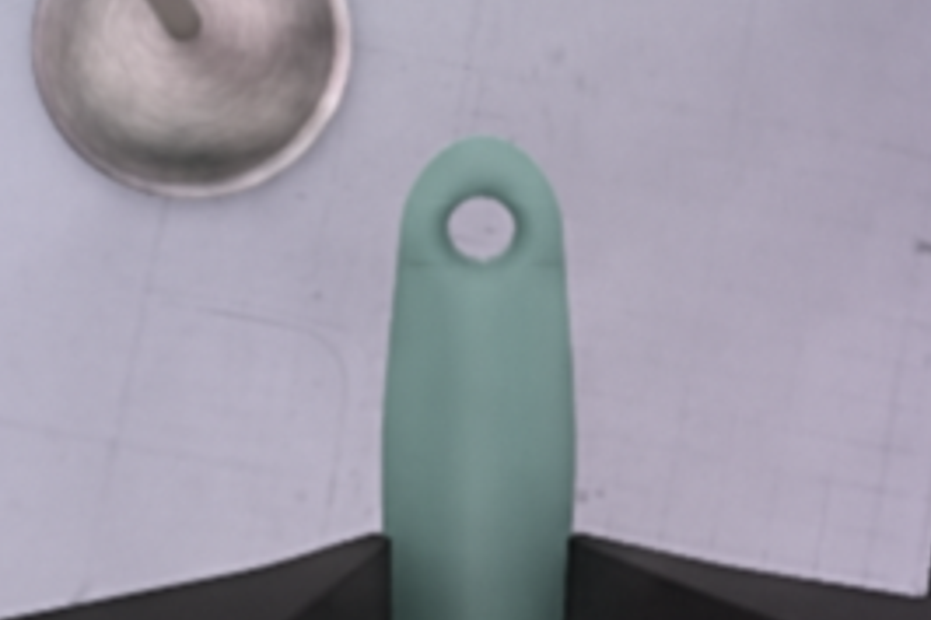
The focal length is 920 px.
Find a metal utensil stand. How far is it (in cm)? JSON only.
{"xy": [225, 50], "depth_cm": 40.7}
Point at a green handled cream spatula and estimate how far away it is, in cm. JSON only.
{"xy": [477, 555], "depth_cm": 8.6}
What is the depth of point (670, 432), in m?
0.421
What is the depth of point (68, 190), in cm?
42.4
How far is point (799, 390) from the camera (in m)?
0.422
